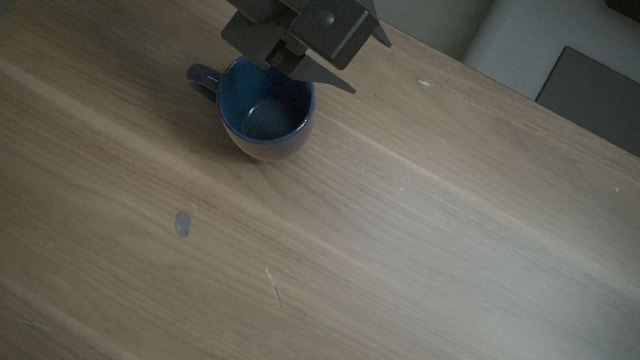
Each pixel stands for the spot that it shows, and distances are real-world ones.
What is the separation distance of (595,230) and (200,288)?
36.6cm

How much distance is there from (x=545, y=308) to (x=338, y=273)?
0.191 metres

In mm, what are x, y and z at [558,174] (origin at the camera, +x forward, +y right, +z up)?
(993, 221, 5)

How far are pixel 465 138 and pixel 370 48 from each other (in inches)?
4.94

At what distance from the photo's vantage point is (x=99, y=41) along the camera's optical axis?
1029 millimetres

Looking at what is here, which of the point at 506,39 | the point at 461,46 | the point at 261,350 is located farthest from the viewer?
the point at 461,46

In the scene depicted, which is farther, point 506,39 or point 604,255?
point 506,39

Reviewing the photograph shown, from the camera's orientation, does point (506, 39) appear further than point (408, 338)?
Yes

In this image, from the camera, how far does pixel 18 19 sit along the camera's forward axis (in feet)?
3.396

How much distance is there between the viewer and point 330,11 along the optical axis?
2.218 ft

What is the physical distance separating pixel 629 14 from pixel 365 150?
2.877ft

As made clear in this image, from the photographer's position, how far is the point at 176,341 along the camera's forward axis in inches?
38.05

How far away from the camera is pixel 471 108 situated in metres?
1.008

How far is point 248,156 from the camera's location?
1.002 m

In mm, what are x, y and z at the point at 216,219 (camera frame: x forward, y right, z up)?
(990, -96, -36)

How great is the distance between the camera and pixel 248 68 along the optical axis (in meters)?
0.940

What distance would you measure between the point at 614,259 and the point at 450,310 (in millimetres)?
158

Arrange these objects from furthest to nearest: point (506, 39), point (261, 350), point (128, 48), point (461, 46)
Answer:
1. point (461, 46)
2. point (506, 39)
3. point (128, 48)
4. point (261, 350)

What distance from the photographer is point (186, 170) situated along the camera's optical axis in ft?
3.281

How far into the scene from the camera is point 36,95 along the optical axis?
3.341 ft

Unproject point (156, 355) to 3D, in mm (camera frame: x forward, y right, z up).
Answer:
(964, -147, -159)

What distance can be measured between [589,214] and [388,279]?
0.642 feet
